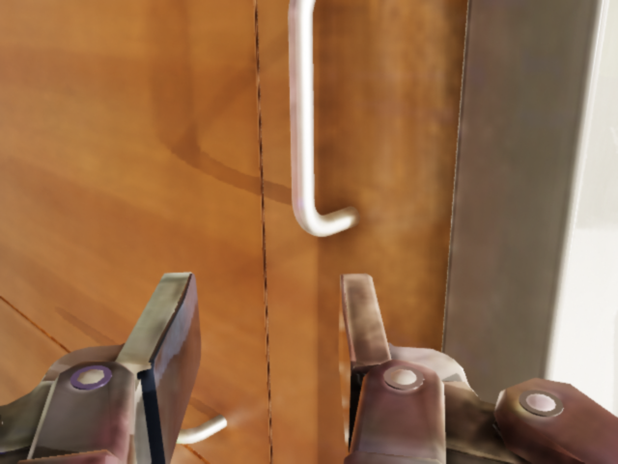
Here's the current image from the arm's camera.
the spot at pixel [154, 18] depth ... 0.346 m.
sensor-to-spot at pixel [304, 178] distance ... 0.245 m.
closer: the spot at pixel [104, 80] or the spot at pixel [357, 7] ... The spot at pixel [357, 7].
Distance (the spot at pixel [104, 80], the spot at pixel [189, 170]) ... 0.096 m.
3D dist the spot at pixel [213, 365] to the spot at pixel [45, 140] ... 0.228 m.
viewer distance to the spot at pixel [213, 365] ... 0.395 m.
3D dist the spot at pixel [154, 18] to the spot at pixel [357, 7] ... 0.145 m.
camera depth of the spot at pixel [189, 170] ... 0.359 m.
